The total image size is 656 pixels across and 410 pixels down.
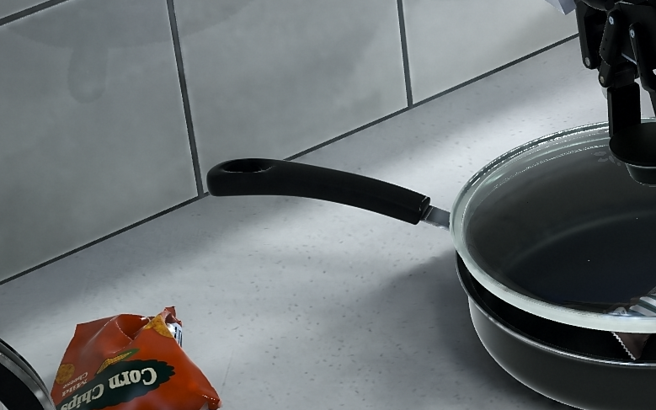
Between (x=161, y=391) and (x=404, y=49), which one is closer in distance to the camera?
(x=161, y=391)

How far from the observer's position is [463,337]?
1.527m

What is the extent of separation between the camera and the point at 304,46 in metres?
1.726

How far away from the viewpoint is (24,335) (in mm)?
1587

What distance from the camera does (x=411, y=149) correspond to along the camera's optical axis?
69.22 inches

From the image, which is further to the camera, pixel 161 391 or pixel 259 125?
pixel 259 125

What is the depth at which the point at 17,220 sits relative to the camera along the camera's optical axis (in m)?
1.635

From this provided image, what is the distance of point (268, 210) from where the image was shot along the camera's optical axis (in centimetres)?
170.0

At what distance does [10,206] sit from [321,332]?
0.838ft

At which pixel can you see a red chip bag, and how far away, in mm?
(119,375), 1430 mm

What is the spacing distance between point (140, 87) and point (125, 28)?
51 mm

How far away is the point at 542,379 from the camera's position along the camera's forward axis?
4.685ft

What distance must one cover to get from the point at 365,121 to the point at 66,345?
35.0cm

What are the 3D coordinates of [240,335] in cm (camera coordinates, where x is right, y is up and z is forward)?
(-6.1, -9.2, 155.8)

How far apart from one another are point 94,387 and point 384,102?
0.455 meters

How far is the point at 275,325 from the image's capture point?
5.131 feet

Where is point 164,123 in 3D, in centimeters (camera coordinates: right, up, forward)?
(-12.3, 6.2, 167.8)

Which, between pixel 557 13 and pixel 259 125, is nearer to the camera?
pixel 259 125
